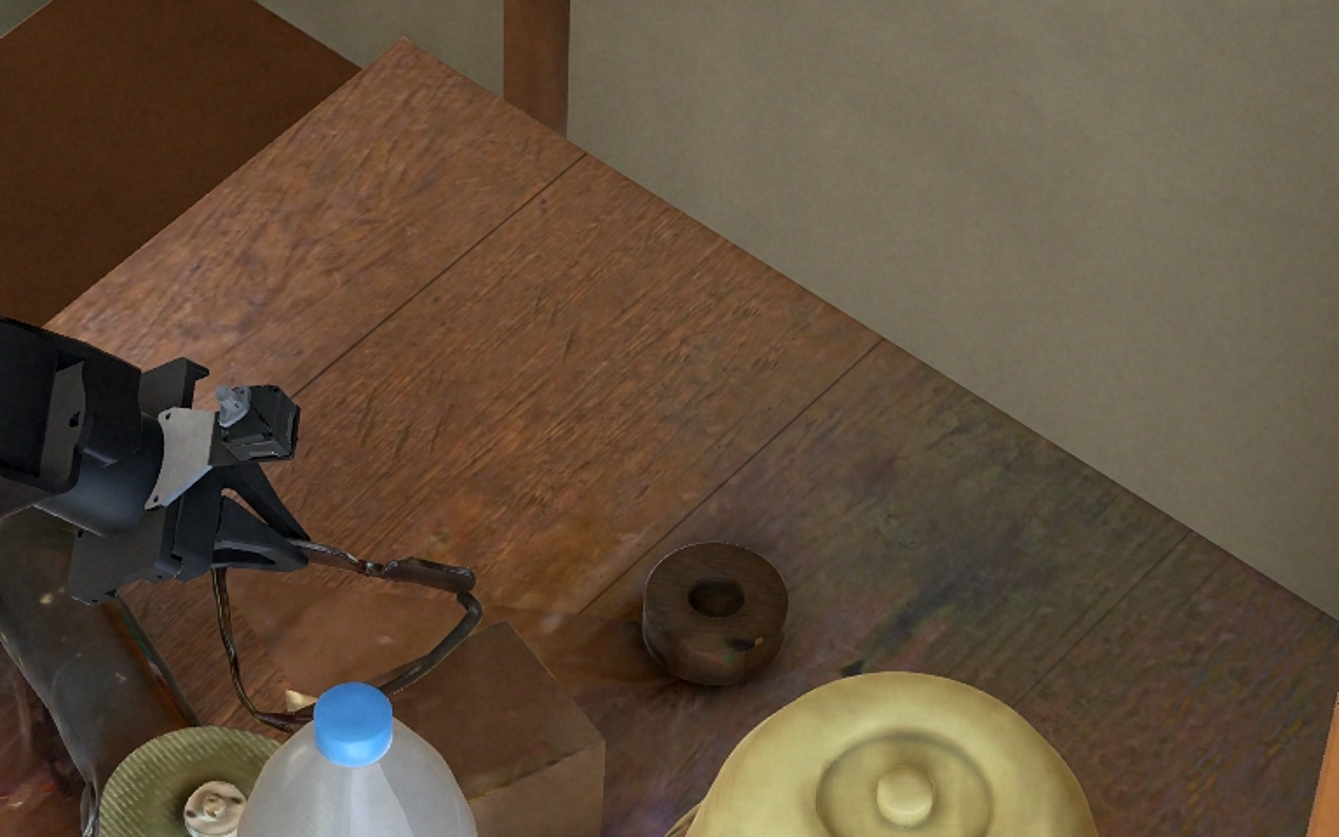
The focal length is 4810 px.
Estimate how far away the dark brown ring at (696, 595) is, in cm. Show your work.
Physical size ≈ 6.9 cm
Opposite edges: (643, 613), (787, 613)
Size in pixels = 787 - 643 = 144 px
Depth = focal length * physical size / size in pixels = 4810 * 6.9 / 144 = 230.5 cm
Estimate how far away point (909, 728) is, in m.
2.111
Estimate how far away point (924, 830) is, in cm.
208.0
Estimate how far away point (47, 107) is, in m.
2.973
